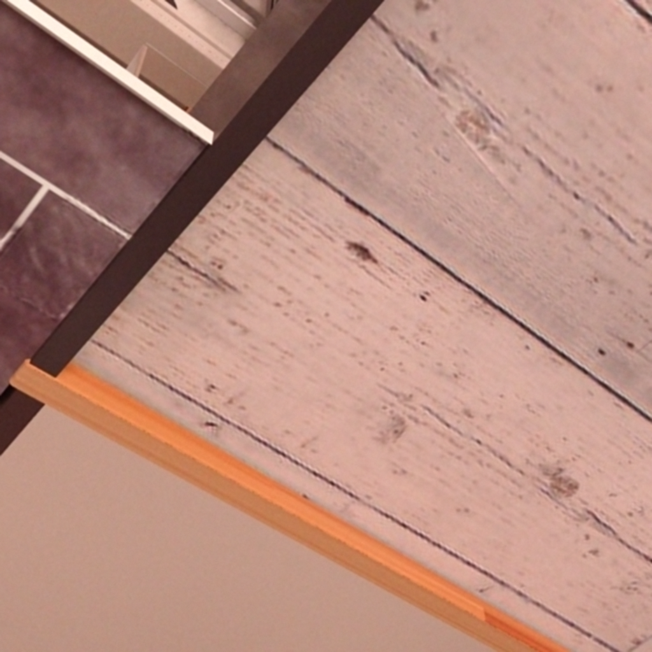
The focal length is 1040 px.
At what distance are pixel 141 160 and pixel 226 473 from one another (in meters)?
0.139

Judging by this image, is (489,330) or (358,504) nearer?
(489,330)

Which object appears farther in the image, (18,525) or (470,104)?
(18,525)

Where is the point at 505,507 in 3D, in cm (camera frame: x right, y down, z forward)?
(7.7, 7.8, 44.5)

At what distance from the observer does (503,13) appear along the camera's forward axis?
1.049ft

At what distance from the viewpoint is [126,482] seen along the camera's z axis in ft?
1.363

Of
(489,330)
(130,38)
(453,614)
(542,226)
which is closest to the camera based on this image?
(542,226)

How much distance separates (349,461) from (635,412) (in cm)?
11.6

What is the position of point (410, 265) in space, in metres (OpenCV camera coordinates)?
(0.030, -0.022, 0.373)

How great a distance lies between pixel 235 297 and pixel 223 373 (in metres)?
0.036

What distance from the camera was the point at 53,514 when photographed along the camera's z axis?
0.425 m

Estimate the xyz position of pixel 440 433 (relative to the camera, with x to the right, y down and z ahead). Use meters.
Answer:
(0.046, 0.043, 0.419)

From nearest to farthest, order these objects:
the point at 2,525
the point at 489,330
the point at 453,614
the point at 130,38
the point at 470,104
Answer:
the point at 470,104 < the point at 489,330 < the point at 2,525 < the point at 453,614 < the point at 130,38

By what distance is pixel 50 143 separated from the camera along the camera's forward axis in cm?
33.1

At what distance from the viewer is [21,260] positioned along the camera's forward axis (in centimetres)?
35.7

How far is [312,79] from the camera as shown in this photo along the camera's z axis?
31.8cm

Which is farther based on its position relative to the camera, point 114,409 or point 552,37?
point 114,409

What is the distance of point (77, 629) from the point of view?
1.535ft

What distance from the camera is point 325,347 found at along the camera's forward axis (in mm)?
394

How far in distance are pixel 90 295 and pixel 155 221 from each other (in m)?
0.039

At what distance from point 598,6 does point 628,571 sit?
0.263 metres

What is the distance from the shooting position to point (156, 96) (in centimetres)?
32.4

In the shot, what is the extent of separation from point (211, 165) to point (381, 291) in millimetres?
82
